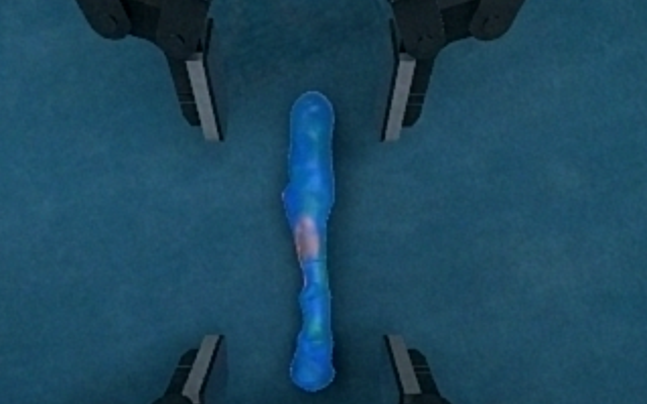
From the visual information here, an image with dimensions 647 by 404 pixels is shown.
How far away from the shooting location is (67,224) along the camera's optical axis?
22.7 cm

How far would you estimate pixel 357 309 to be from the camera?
8.77 inches

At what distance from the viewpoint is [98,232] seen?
0.743 ft

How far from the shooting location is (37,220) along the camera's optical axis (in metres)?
0.227

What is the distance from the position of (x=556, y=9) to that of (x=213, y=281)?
0.201 m

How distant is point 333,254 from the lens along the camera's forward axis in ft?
0.745

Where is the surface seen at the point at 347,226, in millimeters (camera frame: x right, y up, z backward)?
(10, -13, -230)

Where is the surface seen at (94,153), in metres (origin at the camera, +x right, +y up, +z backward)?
(-0.105, 0.020, -0.233)

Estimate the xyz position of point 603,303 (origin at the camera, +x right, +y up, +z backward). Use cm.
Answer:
(12.4, -4.7, -22.6)

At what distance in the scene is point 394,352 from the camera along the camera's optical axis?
0.549 ft

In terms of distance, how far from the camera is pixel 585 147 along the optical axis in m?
0.239

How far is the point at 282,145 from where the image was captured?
236mm

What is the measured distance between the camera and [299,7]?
24.9 cm

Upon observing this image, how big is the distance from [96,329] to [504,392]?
0.183m

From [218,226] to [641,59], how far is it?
8.21 inches
